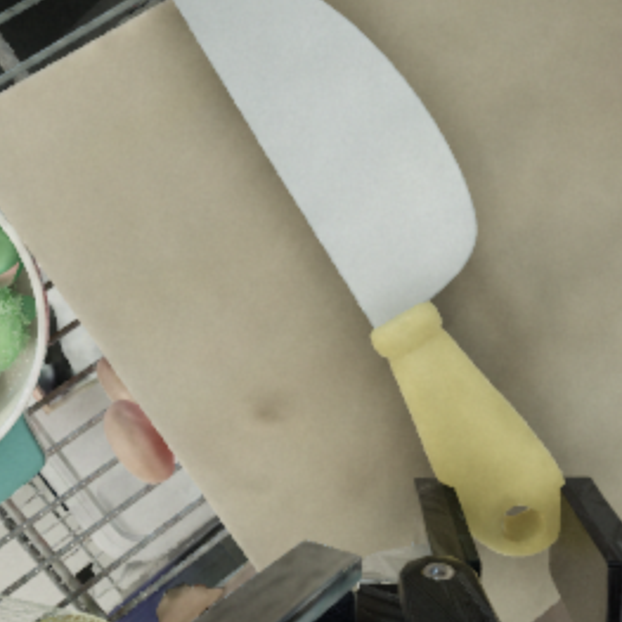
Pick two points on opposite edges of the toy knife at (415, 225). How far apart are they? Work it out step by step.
Real size ≈ 2.7 cm
Opposite edges: (338, 268), (470, 195)
Apparent size = sqrt((470 - 338)^2 + (268 - 195)^2) = 151 px
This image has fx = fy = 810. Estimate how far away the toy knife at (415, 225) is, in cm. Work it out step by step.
Distance = focal length * real size / apparent size = 810 * 2.7 / 151 = 14.5 cm
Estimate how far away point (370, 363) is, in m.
0.166
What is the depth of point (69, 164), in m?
0.146
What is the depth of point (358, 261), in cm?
15.0
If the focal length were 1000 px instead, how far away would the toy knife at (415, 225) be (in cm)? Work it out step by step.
Distance = focal length * real size / apparent size = 1000 * 2.7 / 151 = 17.9 cm
